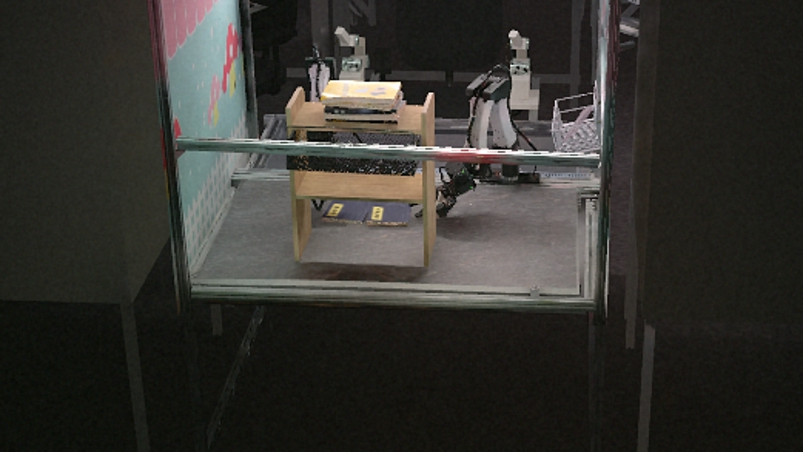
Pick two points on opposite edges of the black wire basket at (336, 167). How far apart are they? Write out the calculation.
Physical span ≈ 36.1 cm
Opposite edges: (286, 161), (416, 168)
Span in pixels = √((416 - 286)² + (168 - 161)²) = 130 px
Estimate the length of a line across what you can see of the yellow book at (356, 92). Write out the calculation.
Physical span ≈ 21.5 cm
Opposite edges: (323, 92), (398, 93)
Span in pixels = √((398 - 323)² + (93 - 92)²) = 75 px
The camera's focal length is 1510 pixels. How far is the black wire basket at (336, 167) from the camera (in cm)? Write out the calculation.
Depth = focal length · physical span / span in pixels = 1510 · 36.1 / 130 = 419.3 cm
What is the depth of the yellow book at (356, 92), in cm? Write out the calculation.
Depth = focal length · physical span / span in pixels = 1510 · 21.5 / 75 = 432.9 cm
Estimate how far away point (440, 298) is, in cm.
433.3
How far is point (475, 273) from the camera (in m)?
4.414
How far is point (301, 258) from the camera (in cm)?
449.6
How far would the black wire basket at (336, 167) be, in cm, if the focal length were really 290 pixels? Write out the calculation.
Depth = focal length · physical span / span in pixels = 290 · 36.1 / 130 = 80.5 cm
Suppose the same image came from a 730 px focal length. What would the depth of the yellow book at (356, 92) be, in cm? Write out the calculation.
Depth = focal length · physical span / span in pixels = 730 · 21.5 / 75 = 209.3 cm
